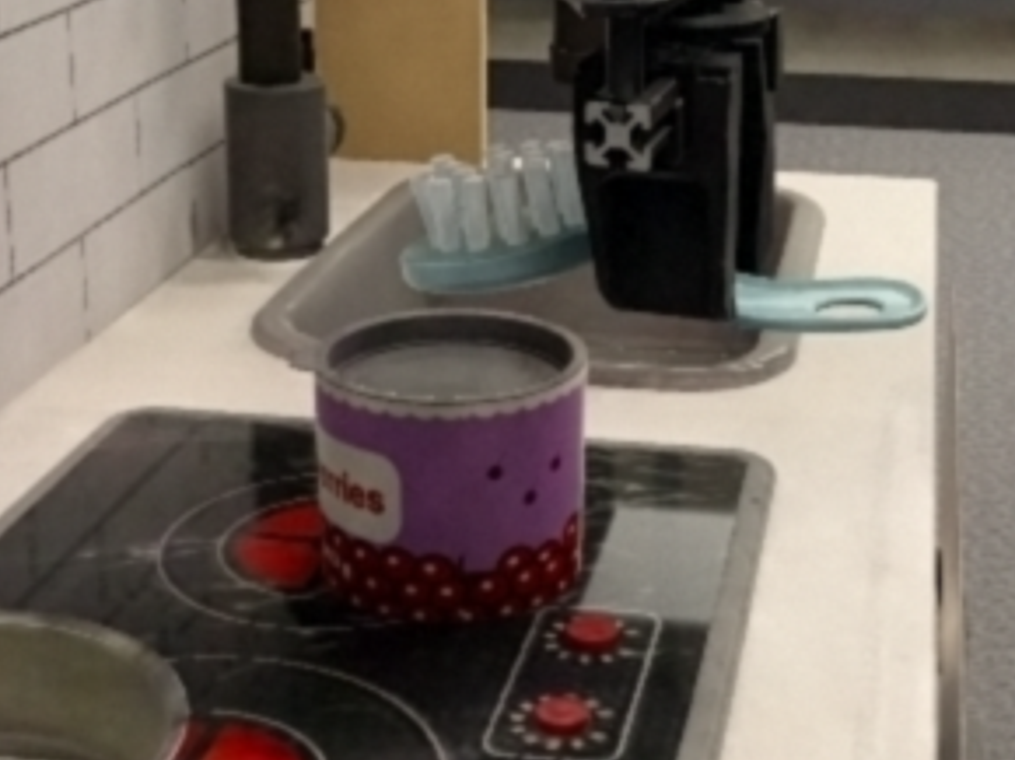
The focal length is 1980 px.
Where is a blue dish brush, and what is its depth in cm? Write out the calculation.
Location: (554, 250)
Edges: (481, 175), (502, 289)
Apparent size = sqrt((502 - 481)^2 + (289 - 175)^2) = 116 px
Real size ≈ 2.1 cm
Depth = focal length * real size / apparent size = 1980 * 2.1 / 116 = 35.8 cm
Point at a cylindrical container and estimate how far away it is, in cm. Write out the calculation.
Location: (467, 527)
Edges: (319, 502), (584, 491)
Apparent size = sqrt((584 - 319)^2 + (502 - 491)^2) = 265 px
Real size ≈ 6.3 cm
Depth = focal length * real size / apparent size = 1980 * 6.3 / 265 = 47.1 cm
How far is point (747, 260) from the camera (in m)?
0.376
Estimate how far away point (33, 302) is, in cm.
61.1
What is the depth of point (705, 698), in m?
0.427
